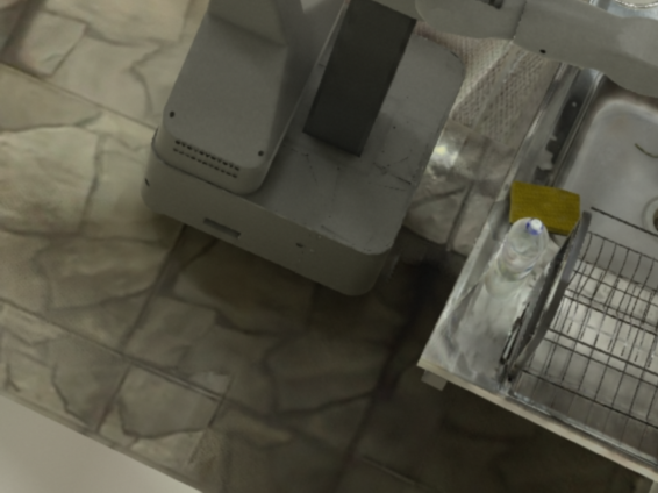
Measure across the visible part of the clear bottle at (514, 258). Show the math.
Actual size ≈ 5.8 cm
Edge pixels: (500, 251), (532, 268)
Size in the image = √((532 − 500)² + (268 − 251)²) = 36 px
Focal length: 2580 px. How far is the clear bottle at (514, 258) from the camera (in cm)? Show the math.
Depth = focal length × actual size / size in the image = 2580 × 5.8 / 36 = 415.7 cm
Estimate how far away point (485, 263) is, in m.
4.188
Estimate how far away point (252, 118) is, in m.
4.789
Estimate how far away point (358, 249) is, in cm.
488.2
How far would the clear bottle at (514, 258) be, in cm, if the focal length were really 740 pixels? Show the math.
Depth = focal length × actual size / size in the image = 740 × 5.8 / 36 = 119.2 cm
